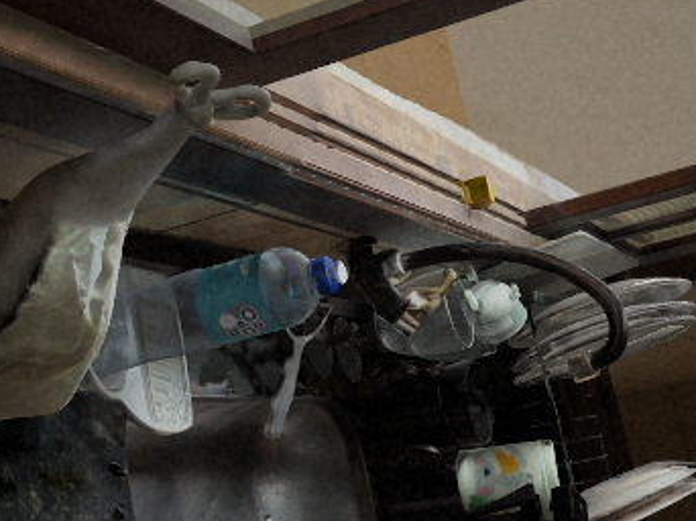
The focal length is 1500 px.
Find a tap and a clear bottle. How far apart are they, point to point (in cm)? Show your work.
Tap: pixel (361, 255), depth ≈ 152.8 cm
Clear bottle: pixel (245, 302), depth ≈ 116.5 cm
Difference across the image ≈ 11.8 cm
Depth difference = 152.8 - 116.5 = 36.3 cm
Straight-line distance = √(difference across the image² + depth difference²) = √(11.8² + 36.3²) = 38.2 cm
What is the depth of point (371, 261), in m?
1.523
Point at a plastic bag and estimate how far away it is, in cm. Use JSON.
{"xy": [58, 247], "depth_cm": 97.9}
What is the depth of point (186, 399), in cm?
135.0
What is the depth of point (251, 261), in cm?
117.8
